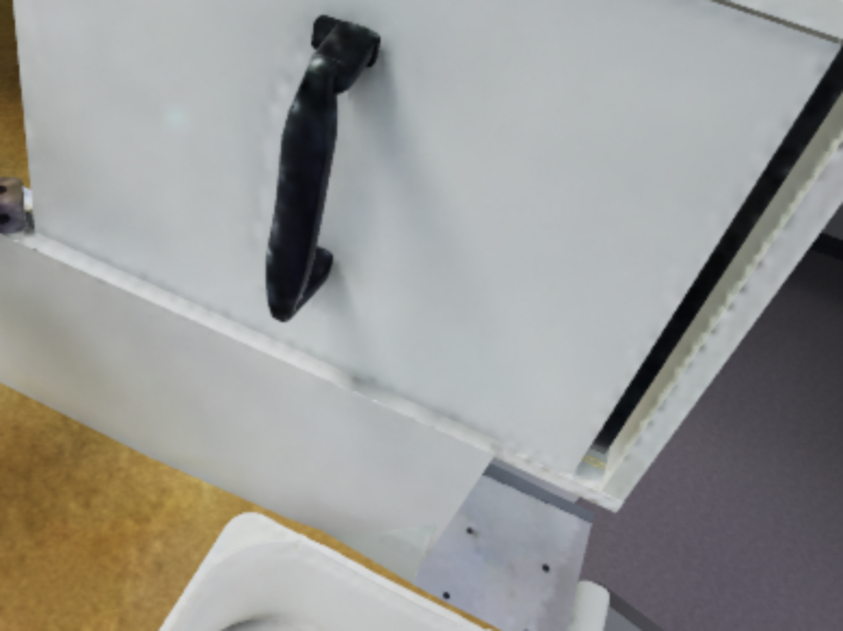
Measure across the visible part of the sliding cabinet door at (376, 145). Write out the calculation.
Actual span ≈ 49.7 cm
Endpoints: (15, 24), (728, 263)
Apparent span = √((728 − 15)² + (263 − 24)²) = 752 px
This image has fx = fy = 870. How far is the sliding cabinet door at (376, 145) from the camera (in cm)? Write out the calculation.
Depth = focal length × actual span ÷ apparent span = 870 × 49.7 ÷ 752 = 57.5 cm
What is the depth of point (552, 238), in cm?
54.7
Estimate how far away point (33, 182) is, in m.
0.71
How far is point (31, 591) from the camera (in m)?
0.77
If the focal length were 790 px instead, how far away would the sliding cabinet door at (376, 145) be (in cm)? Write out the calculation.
Depth = focal length × actual span ÷ apparent span = 790 × 49.7 ÷ 752 = 52.2 cm
